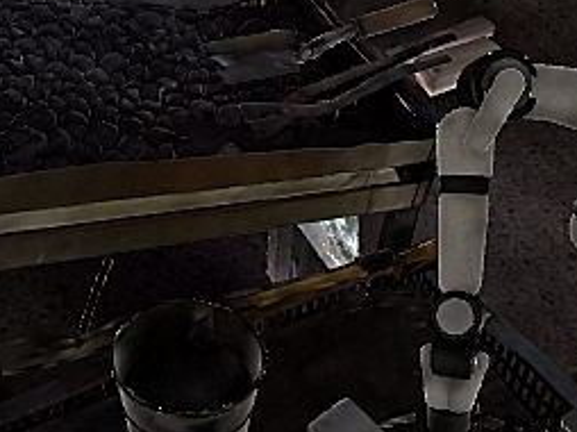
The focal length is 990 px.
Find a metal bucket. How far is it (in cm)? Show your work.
Pixel: (173, 396)
Edge pixels: (118, 386), (256, 386)
Apparent size = 256 - 118 = 138 px
Real size ~ 17.5 cm
Depth = focal length * real size / apparent size = 990 * 17.5 / 138 = 125.5 cm
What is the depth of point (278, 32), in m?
1.69
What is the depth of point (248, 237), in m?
2.41
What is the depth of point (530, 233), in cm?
252.6
